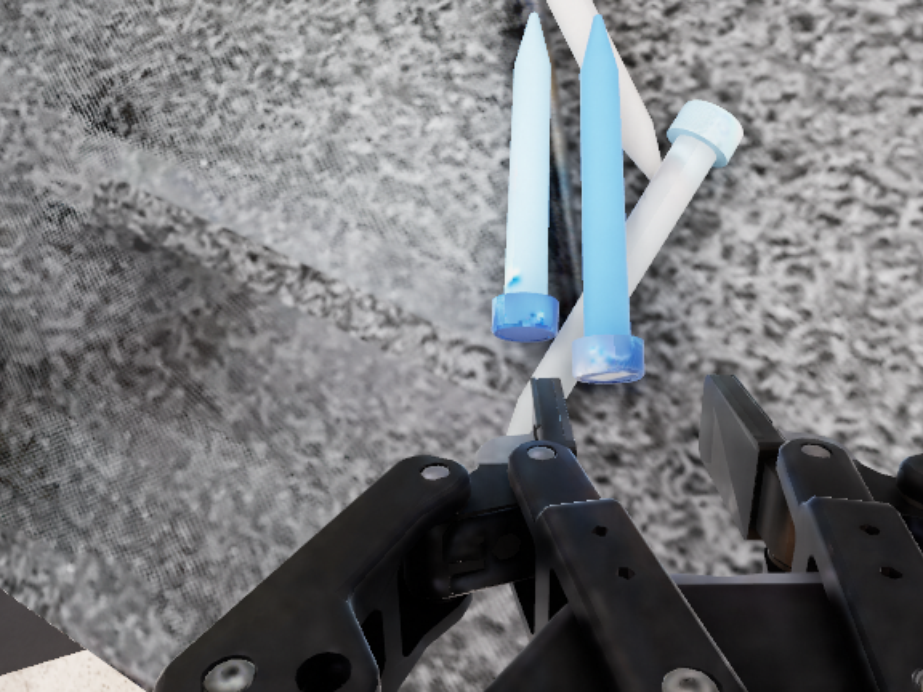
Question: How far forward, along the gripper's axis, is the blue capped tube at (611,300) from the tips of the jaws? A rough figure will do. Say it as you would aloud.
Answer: Two inches.

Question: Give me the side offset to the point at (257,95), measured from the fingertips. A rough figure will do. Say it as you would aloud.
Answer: Five inches left.

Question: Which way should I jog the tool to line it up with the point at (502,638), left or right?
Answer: Left.

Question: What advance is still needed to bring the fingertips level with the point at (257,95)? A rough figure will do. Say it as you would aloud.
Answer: Six inches.

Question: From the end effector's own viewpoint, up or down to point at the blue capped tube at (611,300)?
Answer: Up.

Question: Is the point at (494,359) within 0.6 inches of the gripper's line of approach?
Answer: No.

